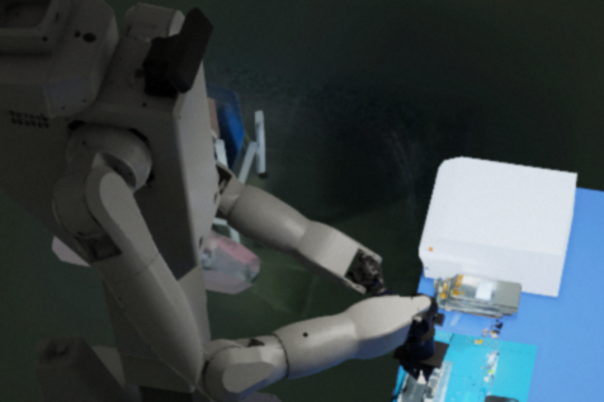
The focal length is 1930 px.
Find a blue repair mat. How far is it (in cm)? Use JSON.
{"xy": [512, 358], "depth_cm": 418.5}
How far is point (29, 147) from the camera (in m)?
3.619
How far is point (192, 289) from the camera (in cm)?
406.4
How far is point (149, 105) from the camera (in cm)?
349.5
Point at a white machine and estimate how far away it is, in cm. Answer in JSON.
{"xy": [512, 209], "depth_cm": 421.8}
